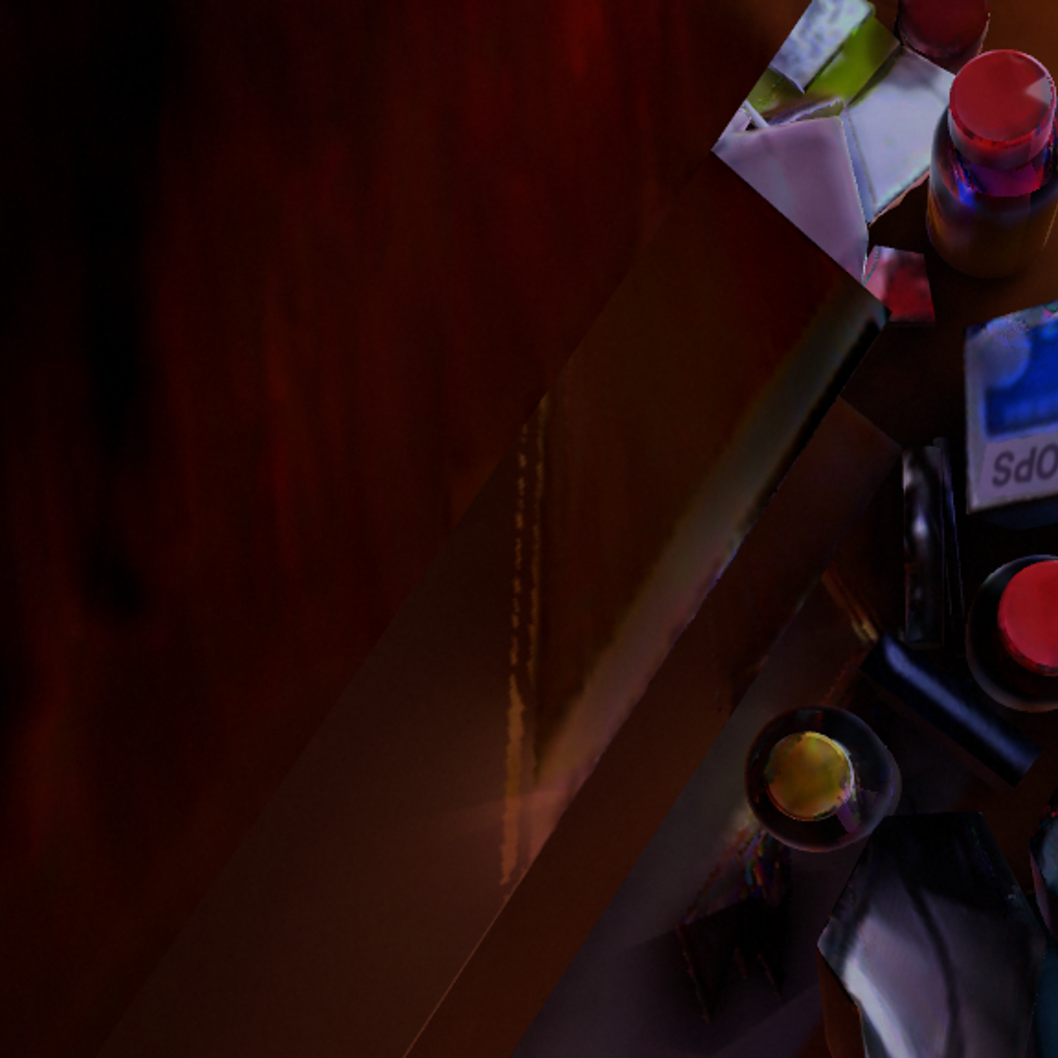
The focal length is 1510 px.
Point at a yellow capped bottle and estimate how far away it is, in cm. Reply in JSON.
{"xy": [844, 766], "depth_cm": 33.2}
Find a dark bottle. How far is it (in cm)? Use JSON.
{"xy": [1012, 223], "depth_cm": 46.0}
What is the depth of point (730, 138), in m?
0.491
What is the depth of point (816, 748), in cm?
33.4
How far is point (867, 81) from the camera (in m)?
0.509
